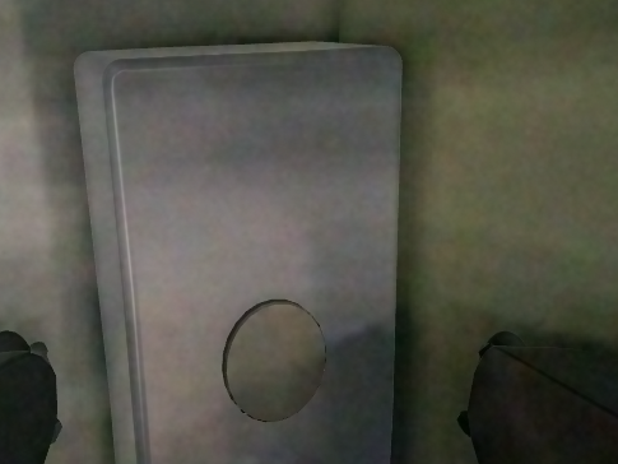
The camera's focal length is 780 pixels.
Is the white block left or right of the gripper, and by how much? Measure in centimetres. Right 0.4 cm
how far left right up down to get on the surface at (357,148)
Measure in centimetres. Right 1.2 cm / up 2.4 cm
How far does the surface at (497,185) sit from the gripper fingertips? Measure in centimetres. Approx. 3.4 cm
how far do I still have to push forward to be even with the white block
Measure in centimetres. Approx. 1.4 cm
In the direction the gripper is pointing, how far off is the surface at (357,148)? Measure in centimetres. Approx. 1.7 cm
